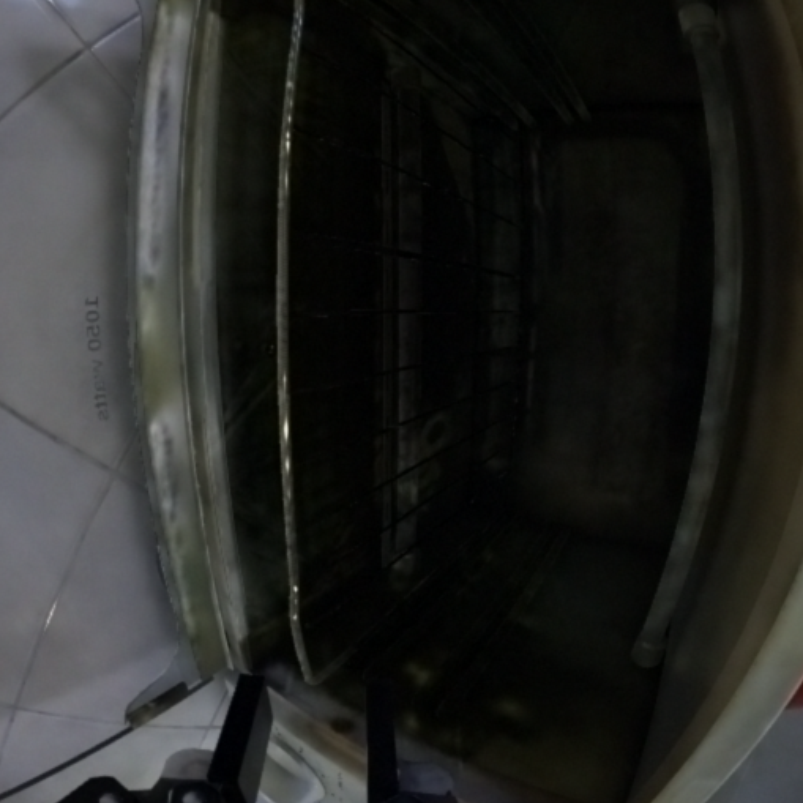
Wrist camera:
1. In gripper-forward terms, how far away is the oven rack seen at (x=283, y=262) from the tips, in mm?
Around 27 mm to go.
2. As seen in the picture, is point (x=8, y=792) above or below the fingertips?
In the picture, point (x=8, y=792) is below the fingertips.
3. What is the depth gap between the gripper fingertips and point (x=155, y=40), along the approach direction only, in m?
0.035 m from the fingertips.
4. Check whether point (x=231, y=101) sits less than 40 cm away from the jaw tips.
yep
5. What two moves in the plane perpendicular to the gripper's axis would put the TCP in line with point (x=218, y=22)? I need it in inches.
Go 1.4 in to the left and 7.9 in up.
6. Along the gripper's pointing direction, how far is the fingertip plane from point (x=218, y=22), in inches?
1.8 in forward.
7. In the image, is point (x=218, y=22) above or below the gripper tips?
In the image, point (x=218, y=22) is above the gripper tips.
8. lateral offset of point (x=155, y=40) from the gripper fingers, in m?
Something like 0.052 m to the left.
